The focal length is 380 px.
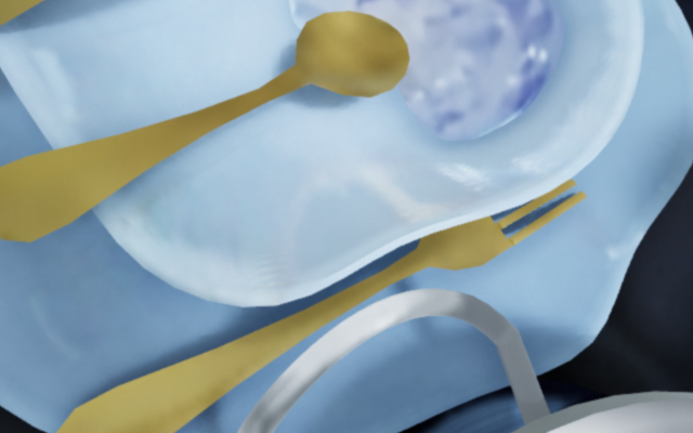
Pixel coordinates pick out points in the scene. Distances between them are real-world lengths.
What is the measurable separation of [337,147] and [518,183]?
0.194ft

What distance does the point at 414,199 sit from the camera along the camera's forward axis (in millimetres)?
107

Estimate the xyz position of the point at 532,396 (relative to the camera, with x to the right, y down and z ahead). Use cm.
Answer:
(4.0, 3.9, 8.5)

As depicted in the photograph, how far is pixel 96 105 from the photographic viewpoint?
0.319ft

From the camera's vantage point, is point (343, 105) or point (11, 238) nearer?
point (11, 238)

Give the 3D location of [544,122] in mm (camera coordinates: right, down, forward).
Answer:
(61, -29, 119)

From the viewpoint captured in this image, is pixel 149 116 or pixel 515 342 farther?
pixel 149 116

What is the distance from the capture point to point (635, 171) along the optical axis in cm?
14.2

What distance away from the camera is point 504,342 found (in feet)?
0.282

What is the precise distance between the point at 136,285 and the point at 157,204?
38 mm

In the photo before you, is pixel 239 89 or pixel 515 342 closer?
pixel 515 342

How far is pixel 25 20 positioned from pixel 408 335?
0.136 meters

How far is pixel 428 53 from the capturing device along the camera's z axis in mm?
125

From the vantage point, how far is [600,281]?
0.129 m

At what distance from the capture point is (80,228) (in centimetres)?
11.8

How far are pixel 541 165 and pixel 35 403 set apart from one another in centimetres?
14.9

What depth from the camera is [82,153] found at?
0.081 m
